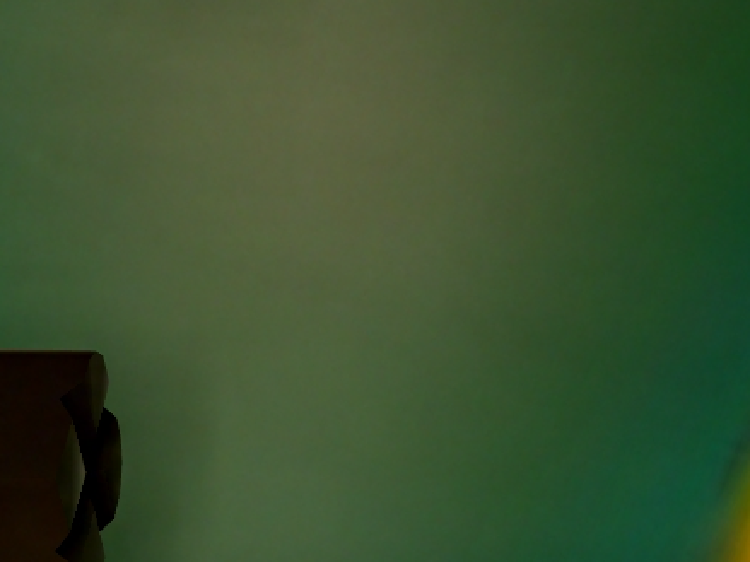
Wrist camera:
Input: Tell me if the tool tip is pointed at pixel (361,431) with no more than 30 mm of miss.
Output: nope
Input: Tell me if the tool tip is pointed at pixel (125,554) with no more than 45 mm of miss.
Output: nope
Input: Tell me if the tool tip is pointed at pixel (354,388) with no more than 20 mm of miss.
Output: nope
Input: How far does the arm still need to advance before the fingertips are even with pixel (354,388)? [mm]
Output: 34 mm
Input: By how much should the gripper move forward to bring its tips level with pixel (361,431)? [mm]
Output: 32 mm
